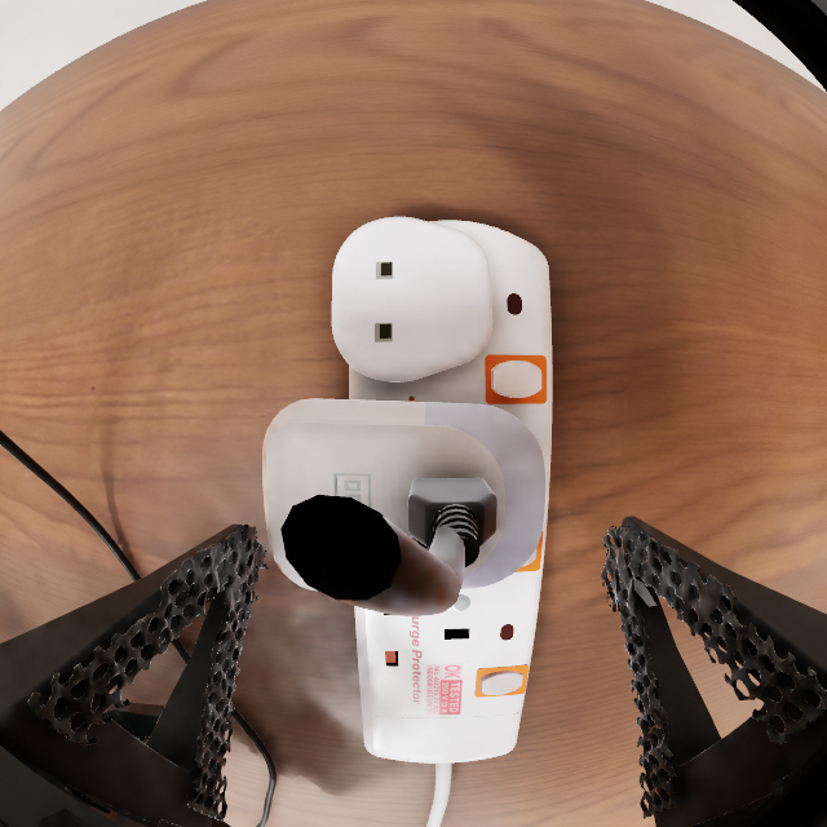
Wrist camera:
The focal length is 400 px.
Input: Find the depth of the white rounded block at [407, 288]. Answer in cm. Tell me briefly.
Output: The depth is 11.5 cm.
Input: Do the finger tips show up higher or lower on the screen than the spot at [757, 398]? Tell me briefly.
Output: In the image, the finger tips appear lower than the spot at [757, 398].
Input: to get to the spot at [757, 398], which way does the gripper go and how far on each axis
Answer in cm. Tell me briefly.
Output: Should be 15.1 cm to the right, 1.9 cm up and 5.5 cm forward.
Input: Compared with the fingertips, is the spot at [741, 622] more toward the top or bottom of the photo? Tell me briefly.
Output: The spot at [741, 622] is closer to the bottom edge than the fingertips.
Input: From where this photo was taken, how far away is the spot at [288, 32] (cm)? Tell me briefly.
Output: 13.9 cm.
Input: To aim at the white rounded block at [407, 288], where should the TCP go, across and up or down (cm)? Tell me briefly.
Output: 0.8 cm to the left and 5.6 cm up, then it's aligned.
